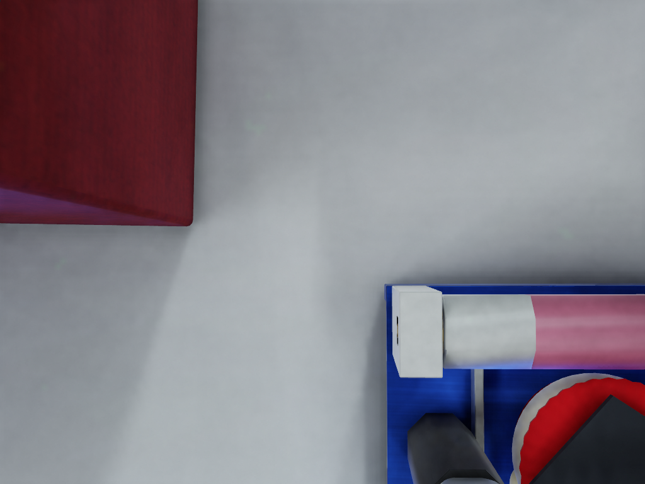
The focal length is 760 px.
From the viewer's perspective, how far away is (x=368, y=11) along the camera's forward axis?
11.56 inches

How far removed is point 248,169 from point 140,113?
0.251ft

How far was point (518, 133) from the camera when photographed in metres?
0.289

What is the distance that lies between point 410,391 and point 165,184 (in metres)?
0.110

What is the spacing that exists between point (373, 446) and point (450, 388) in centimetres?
4.5

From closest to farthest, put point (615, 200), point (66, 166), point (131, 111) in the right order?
point (66, 166) < point (131, 111) < point (615, 200)

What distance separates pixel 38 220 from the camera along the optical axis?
27.1 centimetres

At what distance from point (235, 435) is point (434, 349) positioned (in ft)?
0.369

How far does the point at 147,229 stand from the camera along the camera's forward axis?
0.296m

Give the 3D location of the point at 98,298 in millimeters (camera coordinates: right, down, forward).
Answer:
(-87, 22, 296)

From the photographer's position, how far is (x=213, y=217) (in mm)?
295

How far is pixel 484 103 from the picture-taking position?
290 mm

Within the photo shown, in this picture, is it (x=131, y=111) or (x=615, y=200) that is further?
(x=615, y=200)

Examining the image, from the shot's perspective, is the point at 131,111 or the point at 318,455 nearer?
the point at 131,111

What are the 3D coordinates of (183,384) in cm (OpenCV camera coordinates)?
(-5.4, 5.5, 29.4)

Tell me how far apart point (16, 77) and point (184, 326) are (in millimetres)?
164

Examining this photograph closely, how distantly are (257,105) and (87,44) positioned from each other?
11.9 centimetres

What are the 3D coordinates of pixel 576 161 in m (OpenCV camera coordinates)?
(0.096, -0.030, 0.288)

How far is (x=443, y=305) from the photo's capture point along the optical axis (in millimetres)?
218

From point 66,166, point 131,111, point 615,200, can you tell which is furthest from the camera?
point 615,200

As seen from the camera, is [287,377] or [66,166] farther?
[287,377]

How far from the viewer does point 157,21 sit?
239mm

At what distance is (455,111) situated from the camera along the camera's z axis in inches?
11.45
